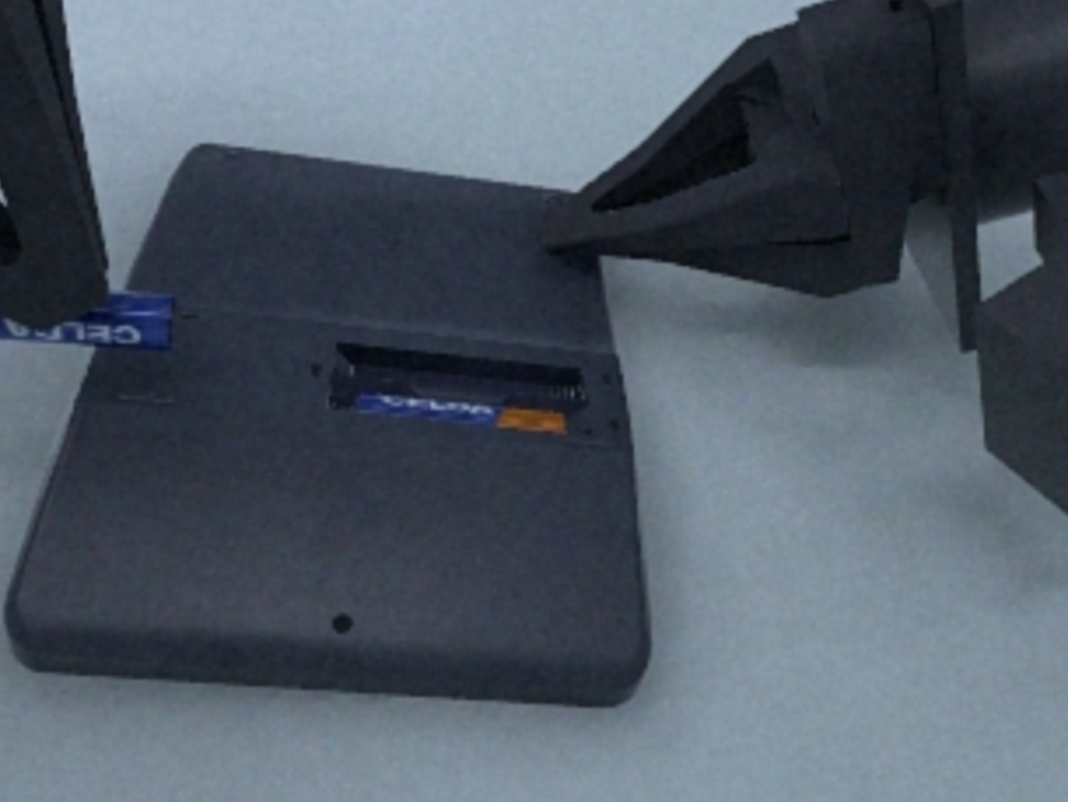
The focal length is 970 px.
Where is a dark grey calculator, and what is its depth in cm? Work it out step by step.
Location: (253, 425)
Opposite edges: (70, 405), (633, 440)
Span in pixels = √((633 − 70)² + (440 − 405)²) = 564 px
Actual span ≈ 10.8 cm
Distance from the camera = focal length × actual span ÷ span in pixels = 970 × 10.8 ÷ 564 = 18.6 cm
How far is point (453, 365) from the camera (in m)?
0.214
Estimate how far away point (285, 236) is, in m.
0.245
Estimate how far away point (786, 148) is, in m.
0.221
